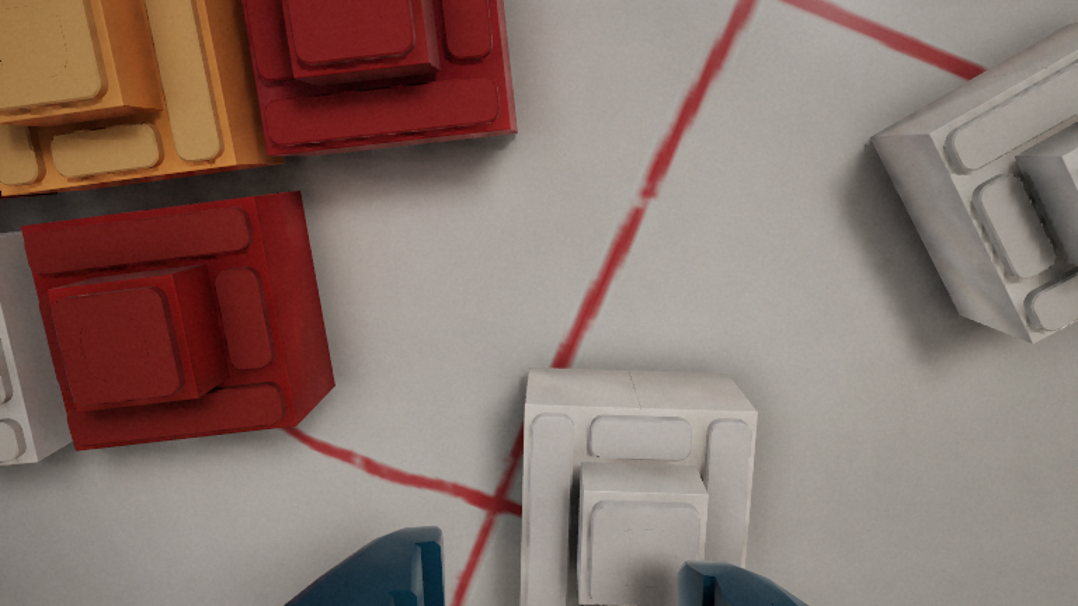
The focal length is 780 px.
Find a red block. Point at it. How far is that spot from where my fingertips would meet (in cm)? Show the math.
Where the fingertips would meet: at (553, 567), depth ≈ 8.9 cm
Red block: at (239, 281), depth ≈ 10.3 cm
Forward = object depth − fingertip depth = 10.3 − 8.9 = 1.4 cm
Right of the fingertips ≈ -4.1 cm
Down from the fingertips ≈ -3.3 cm
Distance = √(forward² + right² + down²) = √(1.4² + (-4.1)² + (-3.3)²) = 5.4 cm
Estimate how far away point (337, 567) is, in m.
0.074
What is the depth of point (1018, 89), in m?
0.098
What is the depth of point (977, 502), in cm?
13.0
